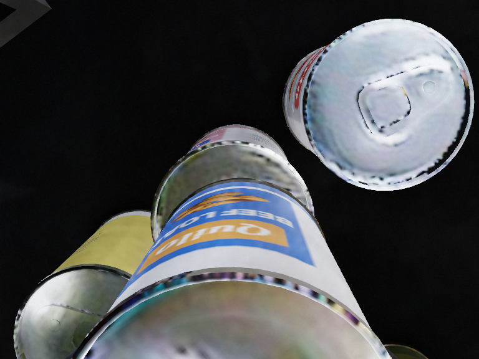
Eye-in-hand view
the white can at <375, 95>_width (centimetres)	5.5
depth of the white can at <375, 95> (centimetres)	16.7
